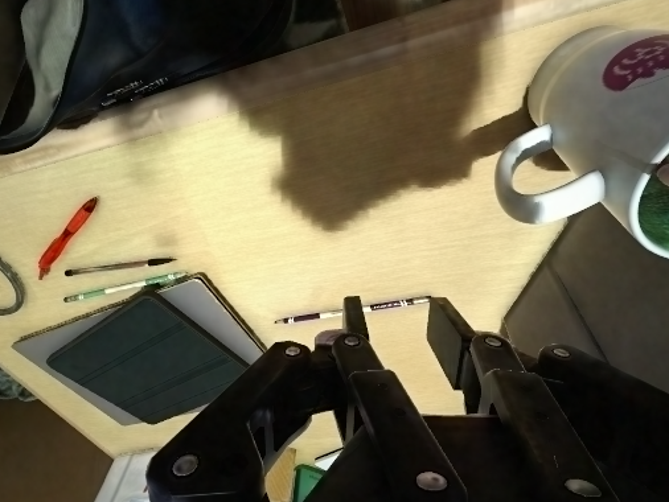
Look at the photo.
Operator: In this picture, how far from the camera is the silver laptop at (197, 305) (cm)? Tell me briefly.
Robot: The camera is separated from the silver laptop at (197, 305) by 42.1 cm.
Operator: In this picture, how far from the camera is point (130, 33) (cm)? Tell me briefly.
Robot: The camera is separated from point (130, 33) by 24.5 cm.
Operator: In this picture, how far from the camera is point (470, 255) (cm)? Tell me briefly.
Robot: The camera is separated from point (470, 255) by 38.6 cm.
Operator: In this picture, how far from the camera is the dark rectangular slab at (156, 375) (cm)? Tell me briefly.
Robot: The camera is separated from the dark rectangular slab at (156, 375) by 49.1 cm.
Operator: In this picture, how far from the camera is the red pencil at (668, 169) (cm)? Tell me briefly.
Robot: The camera is separated from the red pencil at (668, 169) by 16.0 cm.
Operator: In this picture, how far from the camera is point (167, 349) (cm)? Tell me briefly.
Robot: The camera is separated from point (167, 349) by 45.4 cm.
